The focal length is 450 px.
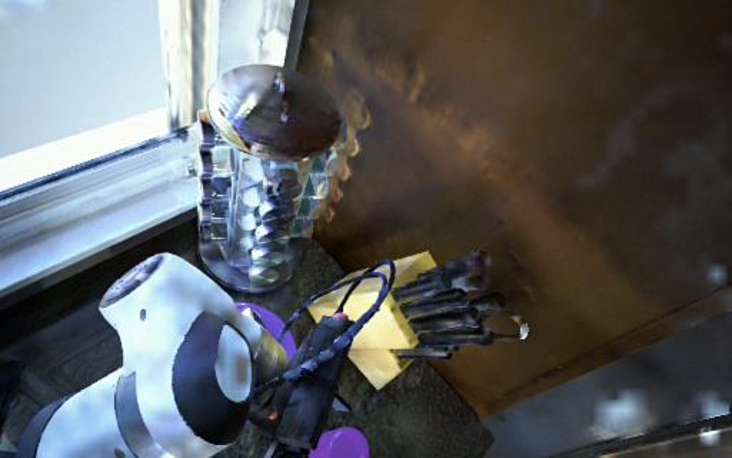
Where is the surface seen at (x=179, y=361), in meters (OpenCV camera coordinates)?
(-0.137, 0.097, 0.333)

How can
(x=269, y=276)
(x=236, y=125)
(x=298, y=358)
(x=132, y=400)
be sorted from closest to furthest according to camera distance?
(x=132, y=400) < (x=298, y=358) < (x=236, y=125) < (x=269, y=276)

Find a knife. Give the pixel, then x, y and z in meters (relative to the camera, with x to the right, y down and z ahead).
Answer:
(485, 335), at (0.133, 0.118, 0.504)

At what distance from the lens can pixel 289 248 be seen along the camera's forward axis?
814 mm

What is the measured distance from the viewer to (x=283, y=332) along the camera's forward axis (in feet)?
1.714

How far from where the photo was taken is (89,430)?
32.7cm

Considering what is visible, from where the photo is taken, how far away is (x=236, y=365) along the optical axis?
369 mm

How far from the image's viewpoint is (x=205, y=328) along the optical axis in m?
0.367

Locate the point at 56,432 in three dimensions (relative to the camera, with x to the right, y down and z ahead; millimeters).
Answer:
(-230, 151, 337)

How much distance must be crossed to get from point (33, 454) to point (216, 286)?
0.590ft

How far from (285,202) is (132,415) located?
306mm

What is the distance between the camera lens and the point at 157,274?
376 mm

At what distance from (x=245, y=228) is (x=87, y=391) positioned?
342 mm

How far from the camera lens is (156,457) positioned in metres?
0.323

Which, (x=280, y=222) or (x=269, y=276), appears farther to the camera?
(x=269, y=276)

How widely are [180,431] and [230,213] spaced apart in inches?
15.45

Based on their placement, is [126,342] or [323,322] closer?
[126,342]

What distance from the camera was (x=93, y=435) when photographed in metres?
0.325
